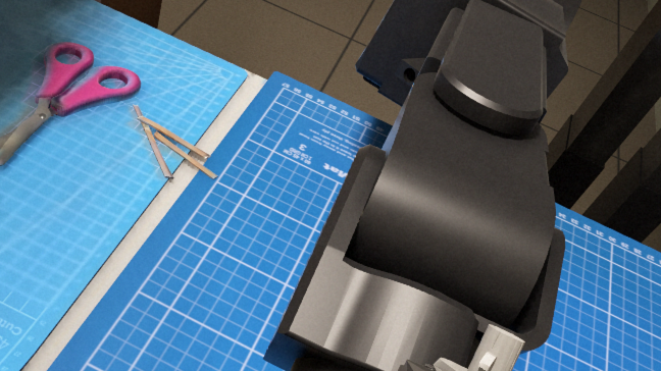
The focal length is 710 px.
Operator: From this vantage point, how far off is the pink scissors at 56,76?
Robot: I'd estimate 0.462 meters.
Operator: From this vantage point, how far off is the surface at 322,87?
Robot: I'd estimate 1.801 meters.
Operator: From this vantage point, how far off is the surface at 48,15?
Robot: I'd estimate 0.514 meters.
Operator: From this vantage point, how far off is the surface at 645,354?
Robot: I'd estimate 0.471 meters.
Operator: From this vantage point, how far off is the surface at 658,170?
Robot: I'd estimate 0.842 meters.
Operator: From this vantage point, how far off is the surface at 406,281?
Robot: I'd estimate 0.210 meters.
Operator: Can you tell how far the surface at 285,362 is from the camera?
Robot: I'd estimate 0.239 meters.
